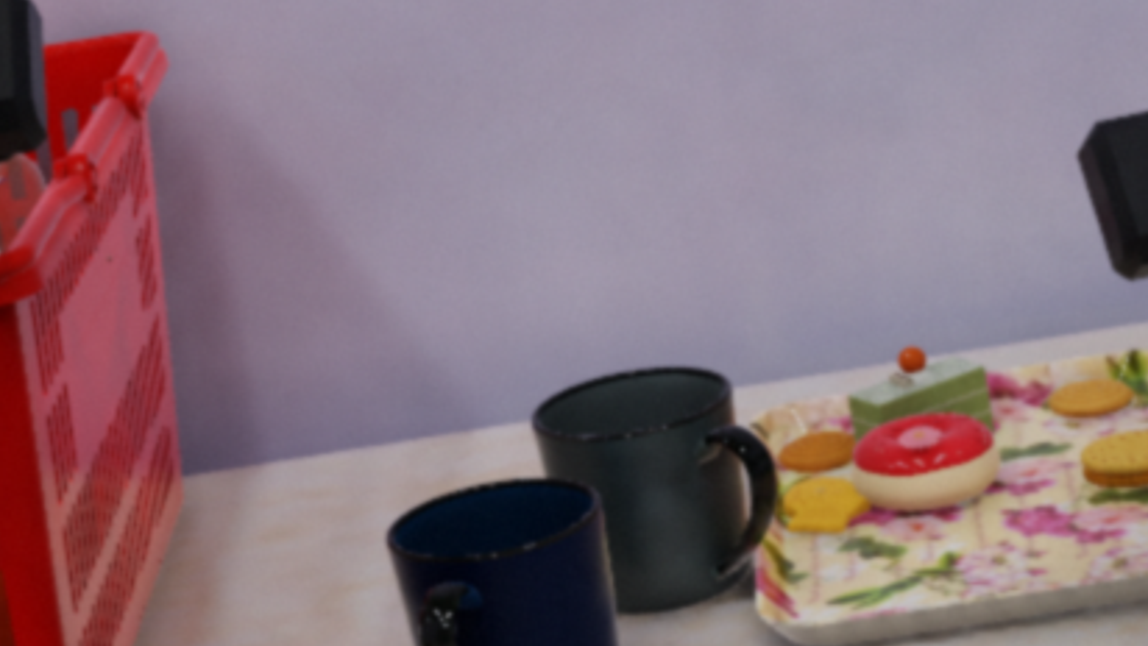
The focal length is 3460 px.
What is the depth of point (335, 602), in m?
1.619
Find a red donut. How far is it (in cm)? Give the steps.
Location: (887, 452)
Opposite edges: (852, 460), (1000, 460)
Apparent span = 1000 - 852 = 148 px
True span ≈ 6.8 cm
Depth = focal length * true span / apparent span = 3460 * 6.8 / 148 = 159.0 cm
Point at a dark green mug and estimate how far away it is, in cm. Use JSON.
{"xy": [650, 471], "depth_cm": 151.2}
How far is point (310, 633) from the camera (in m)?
1.586
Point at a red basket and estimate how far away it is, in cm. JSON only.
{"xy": [37, 316], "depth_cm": 141.4}
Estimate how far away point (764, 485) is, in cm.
150.0
